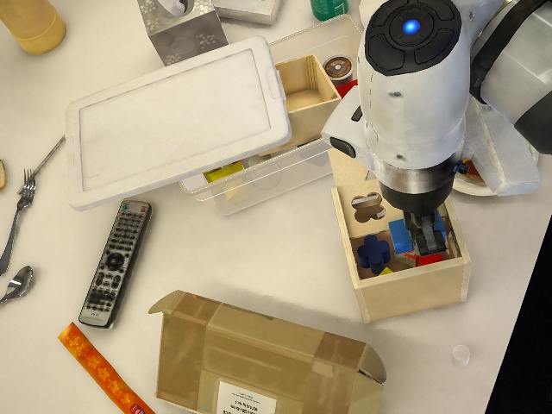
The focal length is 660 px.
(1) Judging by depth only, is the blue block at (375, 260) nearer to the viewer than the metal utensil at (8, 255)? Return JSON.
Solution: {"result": true}
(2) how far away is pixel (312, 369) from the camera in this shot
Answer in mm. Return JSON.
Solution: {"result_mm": 767}
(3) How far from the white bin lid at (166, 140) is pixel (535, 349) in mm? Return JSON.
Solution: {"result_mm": 1065}
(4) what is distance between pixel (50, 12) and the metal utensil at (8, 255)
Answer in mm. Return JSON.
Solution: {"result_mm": 456}
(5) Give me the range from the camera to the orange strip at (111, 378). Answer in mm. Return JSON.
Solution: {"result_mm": 924}
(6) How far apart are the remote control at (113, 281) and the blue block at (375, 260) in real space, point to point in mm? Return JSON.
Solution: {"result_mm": 384}
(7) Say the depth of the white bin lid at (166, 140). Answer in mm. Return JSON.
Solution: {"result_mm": 943}
